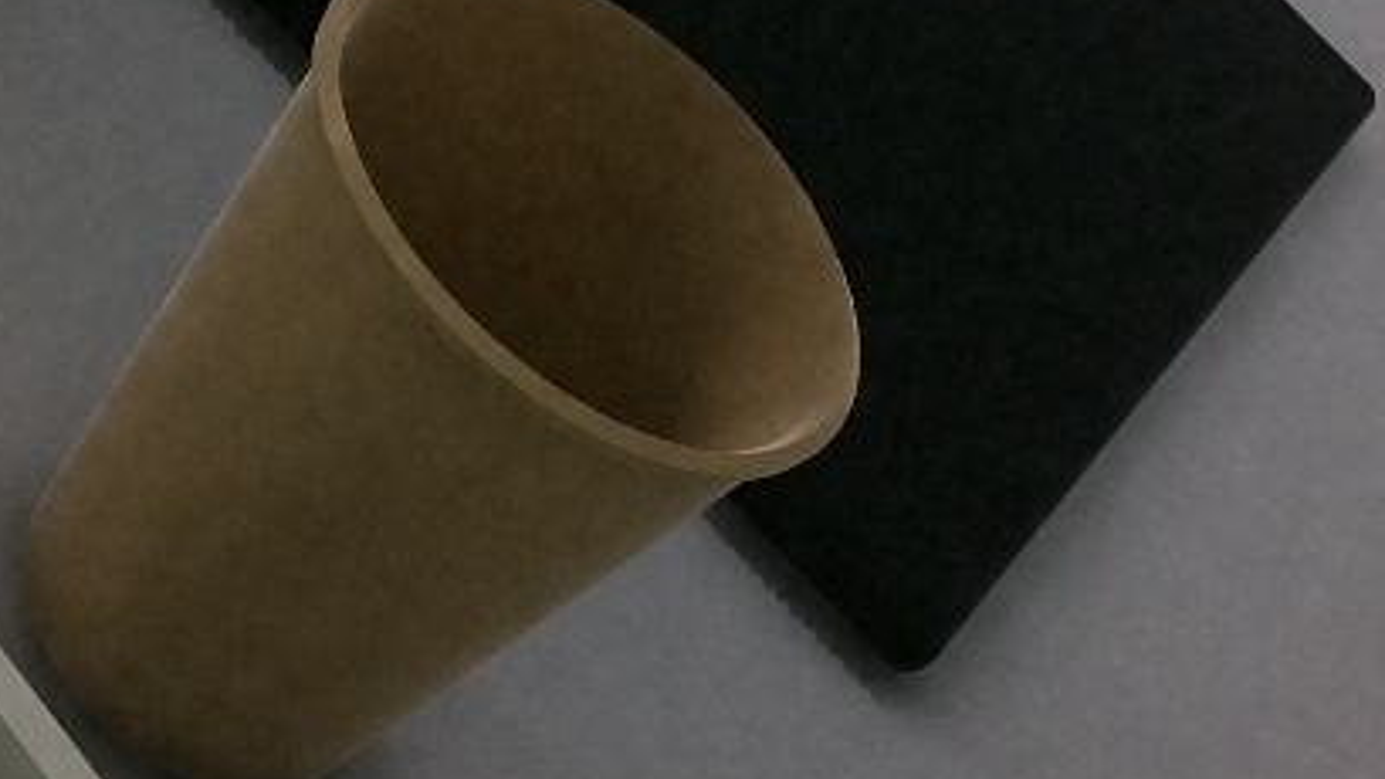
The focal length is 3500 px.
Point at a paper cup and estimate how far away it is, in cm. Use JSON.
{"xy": [387, 431], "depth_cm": 39.1}
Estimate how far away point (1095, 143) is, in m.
0.67
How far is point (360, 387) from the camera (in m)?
0.39
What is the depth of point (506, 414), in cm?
38.3
